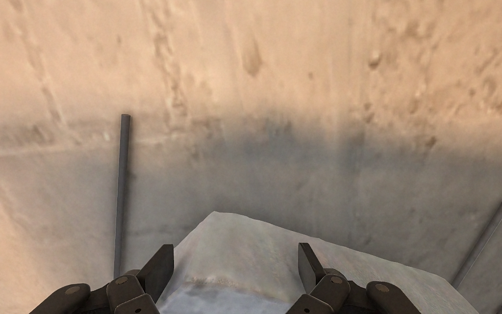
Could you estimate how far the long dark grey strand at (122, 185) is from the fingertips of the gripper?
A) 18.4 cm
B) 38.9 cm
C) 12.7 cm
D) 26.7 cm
C) 12.7 cm
